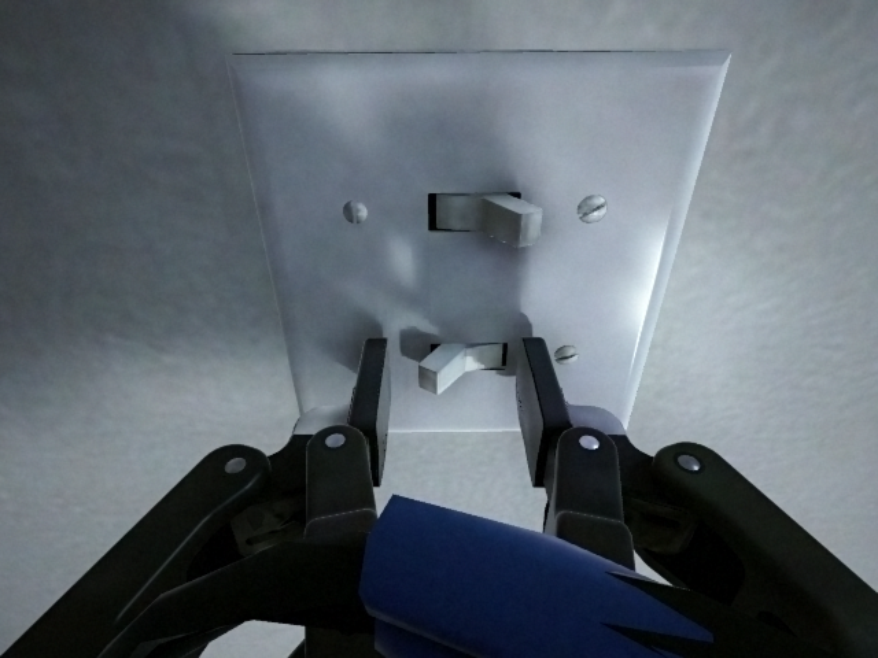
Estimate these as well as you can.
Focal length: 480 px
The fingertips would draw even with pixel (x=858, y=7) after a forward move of 0.8 centimetres.
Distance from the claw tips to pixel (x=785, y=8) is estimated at 11.4 centimetres.
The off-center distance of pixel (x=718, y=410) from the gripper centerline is 9.2 centimetres to the right.
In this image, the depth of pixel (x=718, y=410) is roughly 16.4 centimetres.
